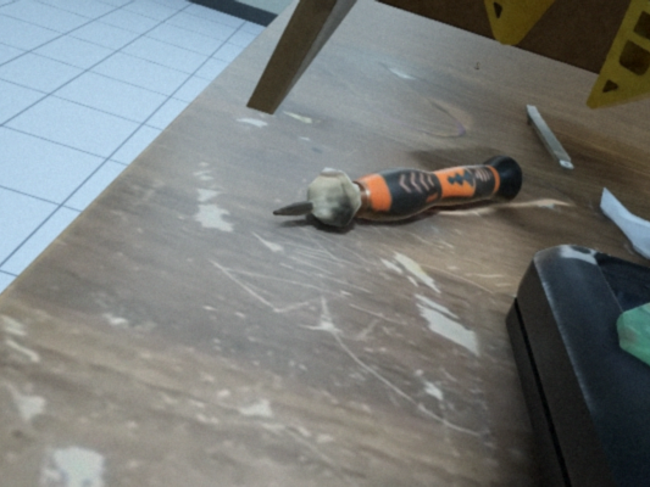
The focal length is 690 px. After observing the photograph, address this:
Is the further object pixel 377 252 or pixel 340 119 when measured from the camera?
pixel 340 119

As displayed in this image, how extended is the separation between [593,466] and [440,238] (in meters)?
0.13

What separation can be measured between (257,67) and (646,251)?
0.21 metres

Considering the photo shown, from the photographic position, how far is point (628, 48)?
0.784 ft

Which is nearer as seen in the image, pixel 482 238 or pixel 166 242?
pixel 166 242

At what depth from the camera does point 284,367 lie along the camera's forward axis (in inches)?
6.59

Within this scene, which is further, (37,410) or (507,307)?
(507,307)

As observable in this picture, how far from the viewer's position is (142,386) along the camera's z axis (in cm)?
14.7

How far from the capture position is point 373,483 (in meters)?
0.14

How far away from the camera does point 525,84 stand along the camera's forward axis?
0.54m

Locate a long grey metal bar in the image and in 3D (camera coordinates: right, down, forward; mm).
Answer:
[546, 132], at (134, -68, 423)

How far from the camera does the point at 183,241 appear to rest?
0.20 m

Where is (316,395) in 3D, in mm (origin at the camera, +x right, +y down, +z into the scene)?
(-2, 36, 162)

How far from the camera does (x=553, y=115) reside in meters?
0.48

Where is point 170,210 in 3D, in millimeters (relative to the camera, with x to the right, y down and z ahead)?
(-49, -11, 215)

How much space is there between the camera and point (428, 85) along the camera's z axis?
0.45 meters

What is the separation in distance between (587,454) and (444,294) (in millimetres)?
85

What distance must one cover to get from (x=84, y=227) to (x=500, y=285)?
5.40 inches
